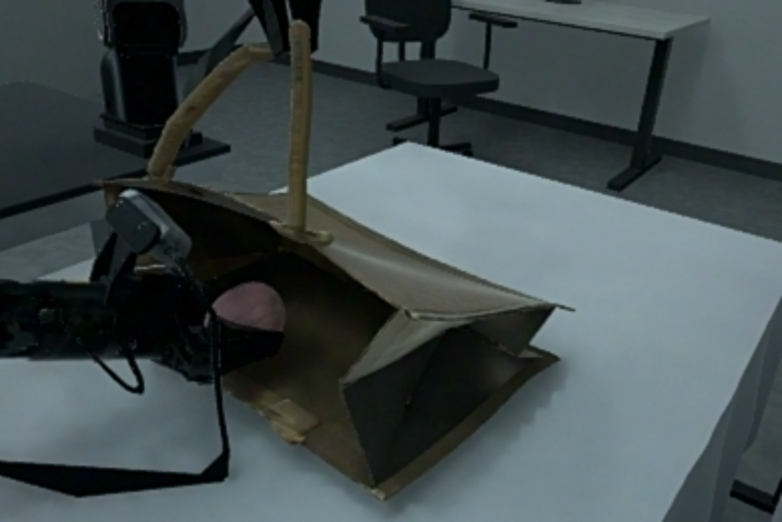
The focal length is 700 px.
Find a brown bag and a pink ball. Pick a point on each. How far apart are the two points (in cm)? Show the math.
Brown bag: pixel (446, 346), depth ≈ 61.9 cm
Pink ball: pixel (267, 304), depth ≈ 57.6 cm
Difference across the image ≈ 15.2 cm
Depth difference = 61.9 − 57.6 = 4.3 cm
Straight-line distance = √(difference across the image² + depth difference²) = √(15.2² + 4.3²) = 15.8 cm
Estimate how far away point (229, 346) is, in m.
0.552
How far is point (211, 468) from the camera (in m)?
0.516
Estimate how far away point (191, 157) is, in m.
0.909
